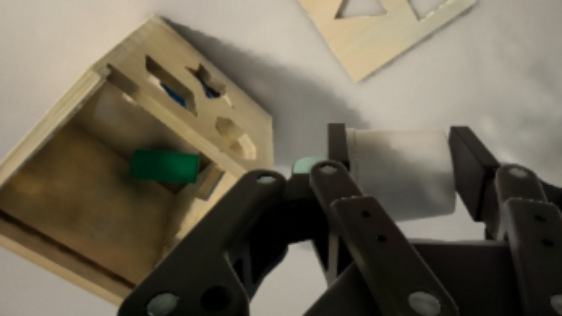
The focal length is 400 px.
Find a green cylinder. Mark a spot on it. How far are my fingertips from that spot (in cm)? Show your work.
Where the fingertips would meet: at (394, 145), depth ≈ 17.1 cm
Green cylinder: at (156, 161), depth ≈ 36.9 cm
Forward = object depth − fingertip depth = 36.9 − 17.1 = 19.8 cm
Right of the fingertips ≈ -18.1 cm
Down from the fingertips ≈ 3.0 cm
Straight-line distance = √(forward² + right² + down²) = √(19.8² + (-18.1)² + 3.0²) = 27.0 cm
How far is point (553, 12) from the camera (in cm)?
38.5
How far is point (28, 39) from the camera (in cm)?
34.0
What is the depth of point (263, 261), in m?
0.12
